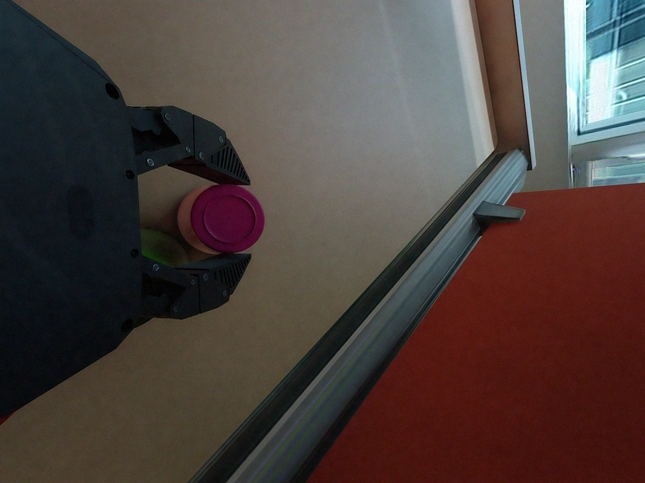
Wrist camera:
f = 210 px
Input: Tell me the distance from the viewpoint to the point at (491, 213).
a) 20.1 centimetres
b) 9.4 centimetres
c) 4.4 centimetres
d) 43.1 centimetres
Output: d) 43.1 centimetres
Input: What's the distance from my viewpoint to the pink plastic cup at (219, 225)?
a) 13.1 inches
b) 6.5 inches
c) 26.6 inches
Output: b) 6.5 inches
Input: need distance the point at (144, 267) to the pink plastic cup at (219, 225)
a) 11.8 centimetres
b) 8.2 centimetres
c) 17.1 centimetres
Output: b) 8.2 centimetres
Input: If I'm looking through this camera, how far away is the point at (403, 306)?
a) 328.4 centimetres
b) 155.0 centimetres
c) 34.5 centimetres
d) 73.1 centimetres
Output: c) 34.5 centimetres
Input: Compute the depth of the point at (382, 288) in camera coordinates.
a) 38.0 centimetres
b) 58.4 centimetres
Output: a) 38.0 centimetres
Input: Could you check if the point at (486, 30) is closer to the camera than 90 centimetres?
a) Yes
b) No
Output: a) Yes
